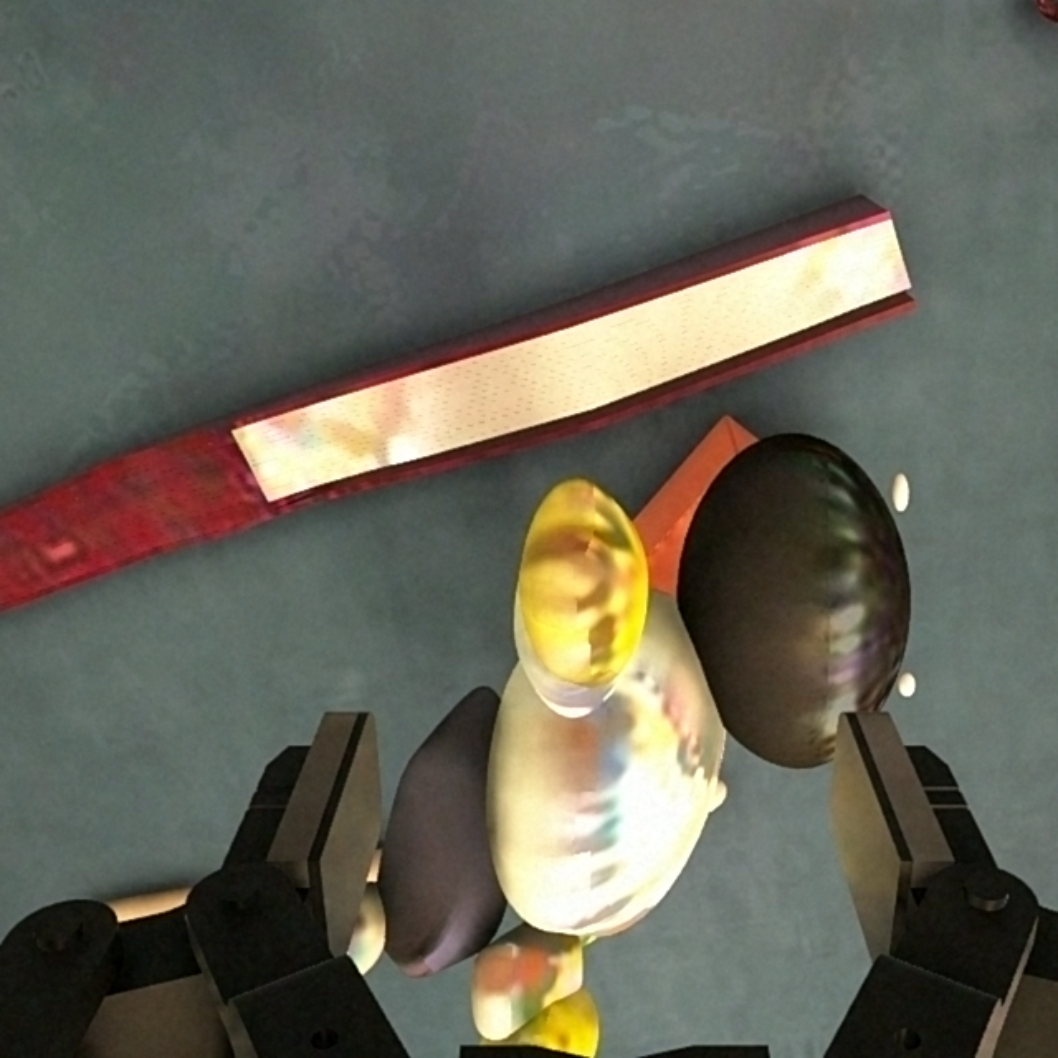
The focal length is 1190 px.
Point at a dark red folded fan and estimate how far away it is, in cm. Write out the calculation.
Position in the image: (281, 450)
Edges: (359, 368), (398, 480)
Span in pixels = √((398 − 359)² + (480 − 368)²) = 119 px
Real span ≈ 3.5 cm
Depth = focal length × real span / span in pixels = 1190 × 3.5 / 119 = 35.0 cm
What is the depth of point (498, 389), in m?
0.33
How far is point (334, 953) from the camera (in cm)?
15.3
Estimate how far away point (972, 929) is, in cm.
13.2
